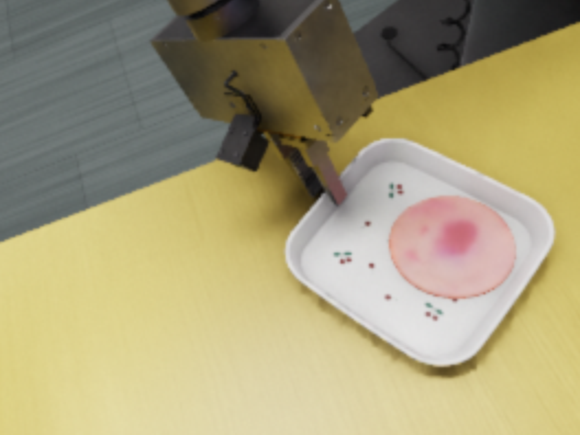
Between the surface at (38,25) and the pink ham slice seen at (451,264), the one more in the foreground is the pink ham slice seen at (451,264).
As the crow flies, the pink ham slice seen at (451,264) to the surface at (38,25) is 1802 mm.
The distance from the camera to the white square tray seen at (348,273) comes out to 435 mm.
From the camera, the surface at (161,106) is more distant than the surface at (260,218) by 1075 mm.
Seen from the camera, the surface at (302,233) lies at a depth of 441 mm.
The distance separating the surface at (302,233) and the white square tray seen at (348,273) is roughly 45 mm.
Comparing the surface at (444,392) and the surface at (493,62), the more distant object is the surface at (493,62).
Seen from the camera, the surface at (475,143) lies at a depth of 487 mm.
